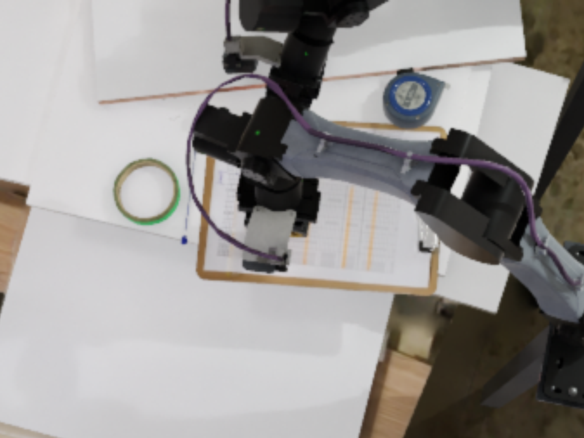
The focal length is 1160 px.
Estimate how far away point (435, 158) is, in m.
1.126
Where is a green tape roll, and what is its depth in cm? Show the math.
Position in the image: (149, 163)
Edge pixels: (146, 157), (146, 224)
Apparent size = 224 - 157 = 67 px
Real size ≈ 9.2 cm
Distance = focal length × real size / apparent size = 1160 × 9.2 / 67 = 159.3 cm
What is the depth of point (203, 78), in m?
1.586
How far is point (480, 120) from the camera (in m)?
1.609
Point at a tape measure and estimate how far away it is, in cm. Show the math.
Position in the image: (401, 104)
Edge pixels: (395, 124), (425, 74)
Apparent size = √((425 - 395)² + (124 - 74)²) = 58 px
Real size ≈ 7.6 cm
Distance = focal length × real size / apparent size = 1160 × 7.6 / 58 = 152.0 cm
